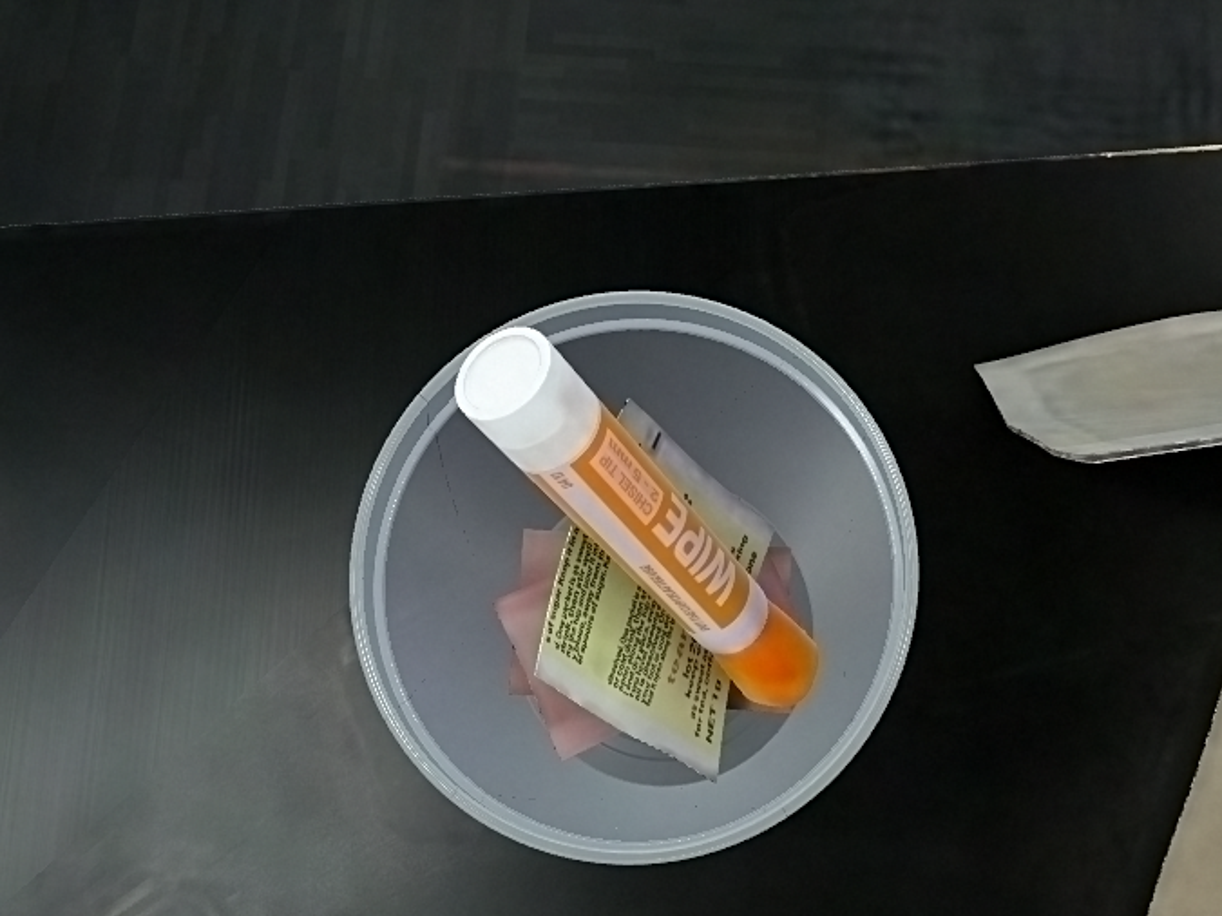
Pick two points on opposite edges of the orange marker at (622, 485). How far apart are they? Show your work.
True span: about 1.7 cm
Endpoints: (581, 527), (649, 458)
Span in pixels = sqrt((649 - 581)^2 + (527 - 458)^2) = 97 px
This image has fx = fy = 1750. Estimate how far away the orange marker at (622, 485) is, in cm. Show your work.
Distance from the camera = focal length * true span / span in pixels = 1750 * 1.7 / 97 = 30.7 cm
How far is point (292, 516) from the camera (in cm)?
40.0
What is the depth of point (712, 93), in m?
1.507
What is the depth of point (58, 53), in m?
1.536
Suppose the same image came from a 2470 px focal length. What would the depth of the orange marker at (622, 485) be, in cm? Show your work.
Distance from the camera = focal length * true span / span in pixels = 2470 * 1.7 / 97 = 43.3 cm
